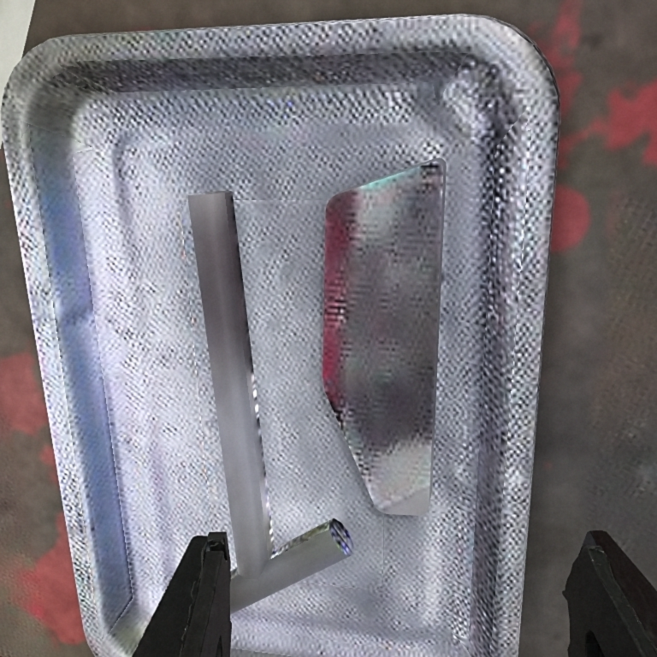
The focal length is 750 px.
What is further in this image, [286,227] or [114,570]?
[114,570]

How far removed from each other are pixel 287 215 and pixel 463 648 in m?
0.199

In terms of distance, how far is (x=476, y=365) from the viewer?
28.4 centimetres

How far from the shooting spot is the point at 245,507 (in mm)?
311

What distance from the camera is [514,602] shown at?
0.965 ft

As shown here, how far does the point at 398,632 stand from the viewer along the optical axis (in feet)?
1.095

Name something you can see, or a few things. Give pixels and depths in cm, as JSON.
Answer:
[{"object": "flat silver metal plate", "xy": [371, 298], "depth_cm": 27.1}]

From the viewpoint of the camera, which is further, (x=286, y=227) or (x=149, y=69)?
(x=286, y=227)

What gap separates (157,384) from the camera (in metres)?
0.322

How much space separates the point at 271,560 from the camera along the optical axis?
1.045 ft

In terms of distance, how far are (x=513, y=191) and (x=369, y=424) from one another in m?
0.101

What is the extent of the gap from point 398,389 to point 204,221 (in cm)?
9.5

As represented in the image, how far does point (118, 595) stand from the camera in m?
0.352

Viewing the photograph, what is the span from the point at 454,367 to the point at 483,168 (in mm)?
76

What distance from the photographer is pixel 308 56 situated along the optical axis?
0.815 ft

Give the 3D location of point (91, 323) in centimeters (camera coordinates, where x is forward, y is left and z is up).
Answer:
(31.3, 9.8, 0.2)

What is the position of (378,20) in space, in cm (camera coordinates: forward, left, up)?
(23.8, -1.6, 9.7)

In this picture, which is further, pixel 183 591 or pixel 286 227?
pixel 286 227
